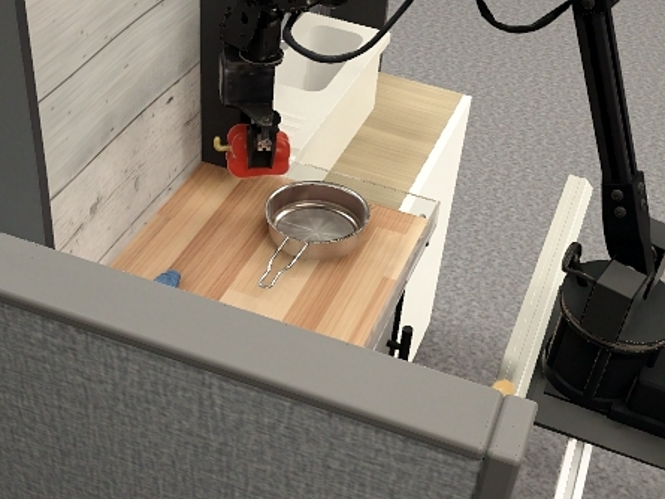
[INFO] the silver metal pan at pixel column 301, row 221 observed depth (centimetres): 98
[INFO] distance pixel column 396, row 67 to the silver metal pan at pixel column 301, row 221 (centimetres): 157
[INFO] pixel column 571, row 142 camera range (centimetres): 228
